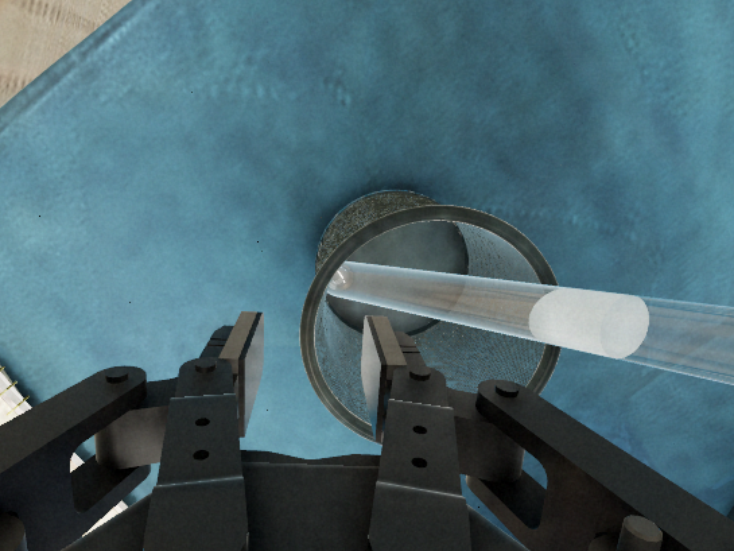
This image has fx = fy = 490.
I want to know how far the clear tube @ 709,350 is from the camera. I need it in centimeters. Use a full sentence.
Looking through the camera, the clear tube @ 709,350 is about 12.5 cm away.

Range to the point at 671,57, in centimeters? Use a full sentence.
The depth of the point at 671,57 is 25.1 cm.

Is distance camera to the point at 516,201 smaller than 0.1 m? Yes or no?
no

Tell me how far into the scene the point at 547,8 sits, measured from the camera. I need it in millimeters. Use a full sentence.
Along the camera's viewing axis, the point at 547,8 is 239 mm out.

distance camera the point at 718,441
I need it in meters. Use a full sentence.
The camera sees the point at 718,441 at a depth of 0.318 m.

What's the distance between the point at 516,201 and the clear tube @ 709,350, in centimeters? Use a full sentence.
As the crow flies, the point at 516,201 to the clear tube @ 709,350 is 14.9 cm.

